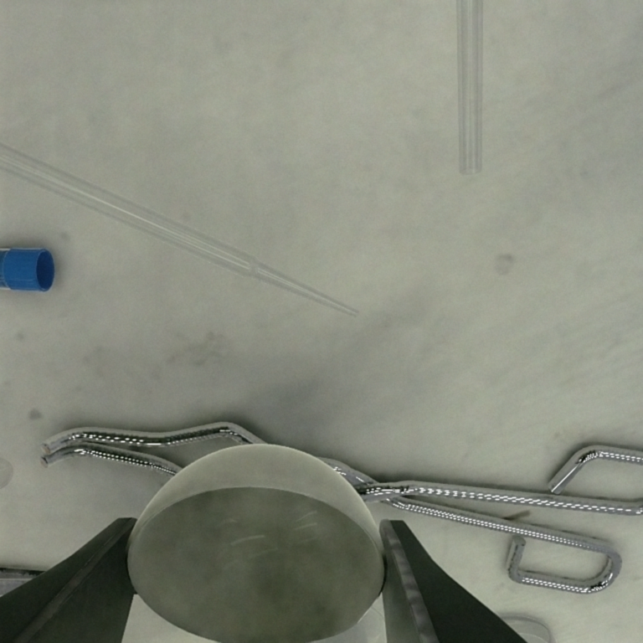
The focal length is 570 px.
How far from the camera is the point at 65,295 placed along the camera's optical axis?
0.181 m

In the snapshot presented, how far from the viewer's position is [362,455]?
213 millimetres

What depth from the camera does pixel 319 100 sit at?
156 millimetres

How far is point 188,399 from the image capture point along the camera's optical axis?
0.657ft

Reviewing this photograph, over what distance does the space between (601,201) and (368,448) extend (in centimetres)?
11.4

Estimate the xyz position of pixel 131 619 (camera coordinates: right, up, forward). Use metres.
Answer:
(-0.084, -0.132, 0.254)

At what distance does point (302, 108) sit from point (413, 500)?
0.148 metres

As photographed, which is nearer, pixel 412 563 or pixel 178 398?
pixel 412 563

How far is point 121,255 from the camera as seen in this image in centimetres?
17.5

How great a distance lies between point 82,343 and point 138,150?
0.068 m

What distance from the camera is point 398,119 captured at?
0.520 feet

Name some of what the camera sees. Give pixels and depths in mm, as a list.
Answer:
- round dish (285, 537): 171 mm
- clear dropper (63, 189): 156 mm

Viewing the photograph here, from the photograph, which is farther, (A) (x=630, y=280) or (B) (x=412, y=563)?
(A) (x=630, y=280)

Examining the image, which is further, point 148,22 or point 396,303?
point 396,303

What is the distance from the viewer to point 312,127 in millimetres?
159

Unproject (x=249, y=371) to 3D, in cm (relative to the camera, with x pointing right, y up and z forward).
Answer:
(-2.4, -1.7, 19.5)

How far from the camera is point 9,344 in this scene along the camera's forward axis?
0.189 meters

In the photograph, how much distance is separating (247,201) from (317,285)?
34 mm
